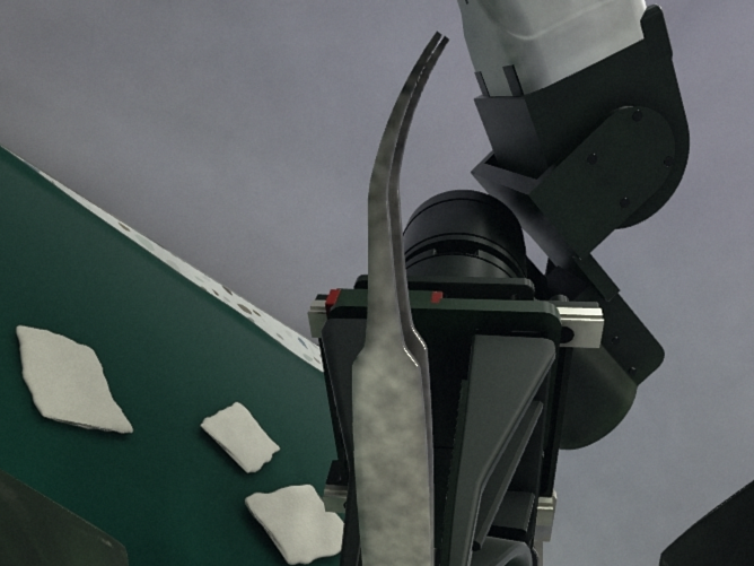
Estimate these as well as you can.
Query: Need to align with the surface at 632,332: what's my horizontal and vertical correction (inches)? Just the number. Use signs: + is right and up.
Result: 3.8, 0.0
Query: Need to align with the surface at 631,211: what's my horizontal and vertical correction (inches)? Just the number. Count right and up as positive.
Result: 3.2, 2.0
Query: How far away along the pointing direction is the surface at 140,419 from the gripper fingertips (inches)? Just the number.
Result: 10.6
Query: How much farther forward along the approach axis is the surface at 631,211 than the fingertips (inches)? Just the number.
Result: 6.5
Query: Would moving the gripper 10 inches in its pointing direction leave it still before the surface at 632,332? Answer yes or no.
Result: no
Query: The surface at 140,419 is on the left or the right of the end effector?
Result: left
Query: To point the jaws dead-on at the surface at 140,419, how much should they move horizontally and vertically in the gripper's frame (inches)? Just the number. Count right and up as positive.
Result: -6.3, -2.3
